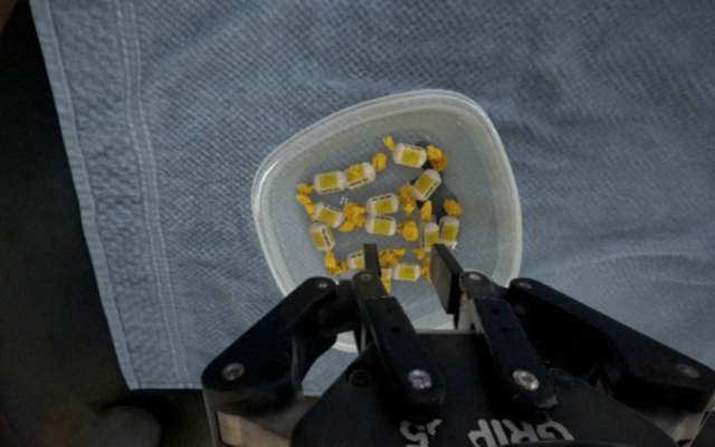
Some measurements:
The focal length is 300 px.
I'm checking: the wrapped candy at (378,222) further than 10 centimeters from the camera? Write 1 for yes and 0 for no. 1
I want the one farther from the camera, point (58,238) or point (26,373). point (26,373)
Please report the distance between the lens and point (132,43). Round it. 21 centimeters
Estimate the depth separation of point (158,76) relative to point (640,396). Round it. 13 centimeters
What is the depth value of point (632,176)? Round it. 25 centimeters
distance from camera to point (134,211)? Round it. 24 centimeters
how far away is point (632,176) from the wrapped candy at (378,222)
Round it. 22 centimeters
